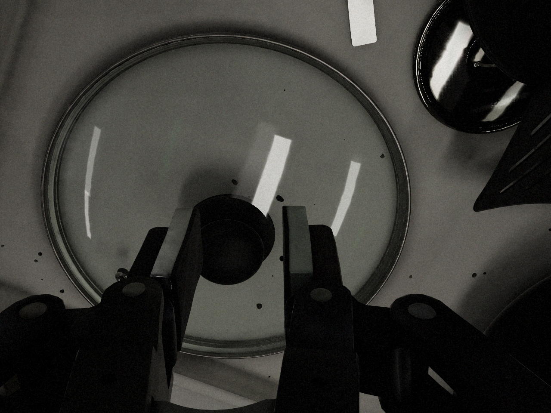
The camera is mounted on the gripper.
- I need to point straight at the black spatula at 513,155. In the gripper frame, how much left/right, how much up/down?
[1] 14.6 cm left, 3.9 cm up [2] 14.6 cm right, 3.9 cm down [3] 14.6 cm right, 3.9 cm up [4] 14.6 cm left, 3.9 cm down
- 2
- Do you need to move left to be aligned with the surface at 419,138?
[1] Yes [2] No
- 2
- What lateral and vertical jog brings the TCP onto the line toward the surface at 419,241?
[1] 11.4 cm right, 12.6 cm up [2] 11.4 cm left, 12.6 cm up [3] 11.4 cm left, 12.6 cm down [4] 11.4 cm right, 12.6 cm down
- 4
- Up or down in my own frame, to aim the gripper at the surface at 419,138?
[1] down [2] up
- 1
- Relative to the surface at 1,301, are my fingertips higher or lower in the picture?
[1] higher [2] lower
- 1
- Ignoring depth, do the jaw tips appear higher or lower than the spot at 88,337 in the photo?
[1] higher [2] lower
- 1
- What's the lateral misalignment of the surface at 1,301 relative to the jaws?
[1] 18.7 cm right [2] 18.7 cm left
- 2
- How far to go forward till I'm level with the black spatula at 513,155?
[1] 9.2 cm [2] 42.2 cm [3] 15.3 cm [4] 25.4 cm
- 3
